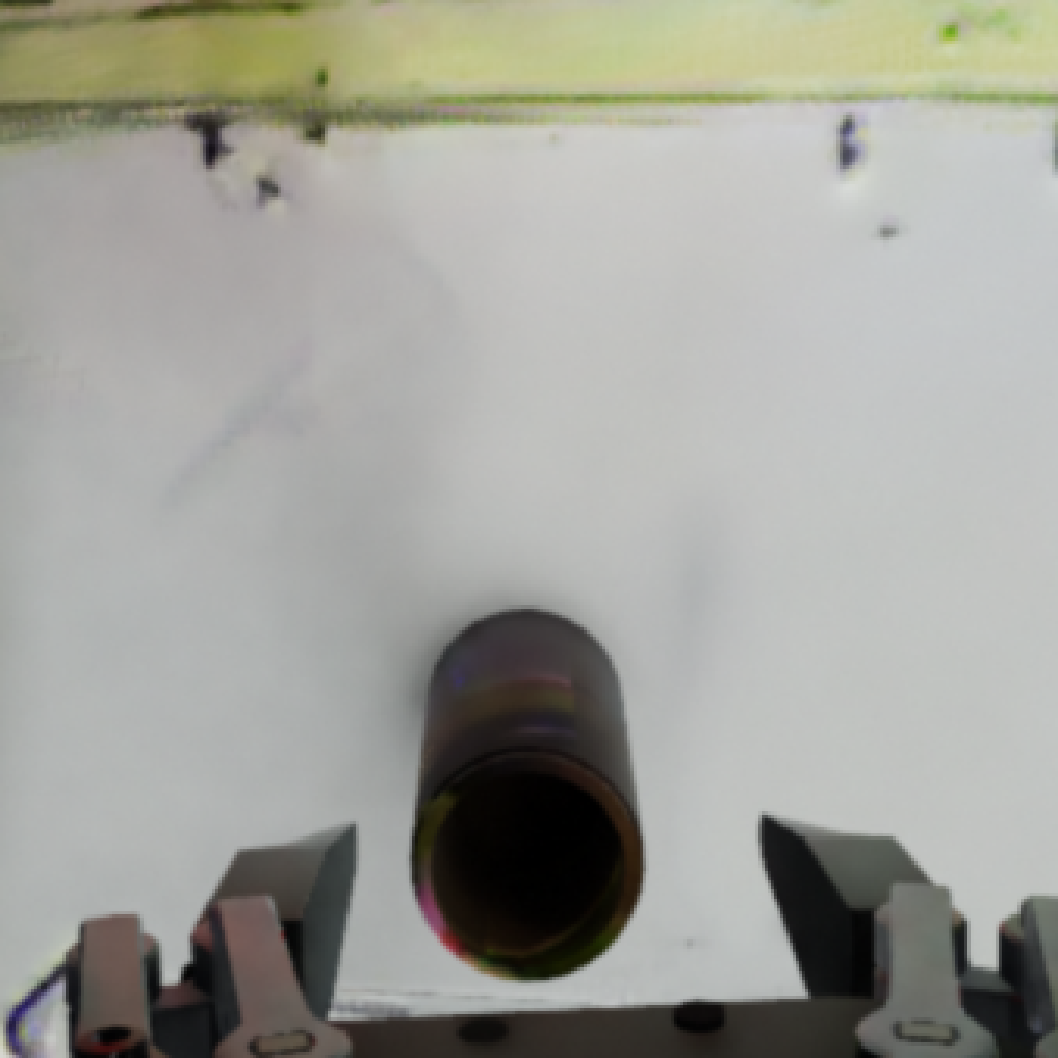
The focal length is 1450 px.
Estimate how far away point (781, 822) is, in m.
0.212
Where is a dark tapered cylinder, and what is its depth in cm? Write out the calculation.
Pixel: (522, 731)
Edge pixels: (415, 807), (633, 783)
Apparent span = √((633 − 415)² + (807 − 783)²) = 219 px
Physical span ≈ 4.5 cm
Distance = focal length × physical span / apparent span = 1450 × 4.5 / 219 = 29.8 cm
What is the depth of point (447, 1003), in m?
0.443
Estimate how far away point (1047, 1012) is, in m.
0.125
